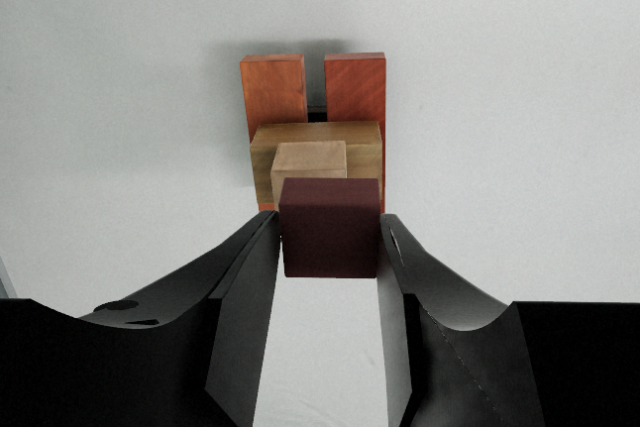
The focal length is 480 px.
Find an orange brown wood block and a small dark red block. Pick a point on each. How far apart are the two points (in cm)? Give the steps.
Orange brown wood block: at (266, 99), depth ≈ 23.3 cm
Small dark red block: at (336, 224), depth ≈ 14.0 cm
Difference in the image plane ≈ 6.4 cm
Depth difference = 23.3 - 14.0 = 9.3 cm
Straight-line distance = √(difference in the image plane² + depth difference²) = √(6.4² + 9.3²) = 11.3 cm
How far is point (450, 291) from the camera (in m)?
0.091
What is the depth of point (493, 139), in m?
0.289
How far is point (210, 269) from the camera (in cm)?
10.0
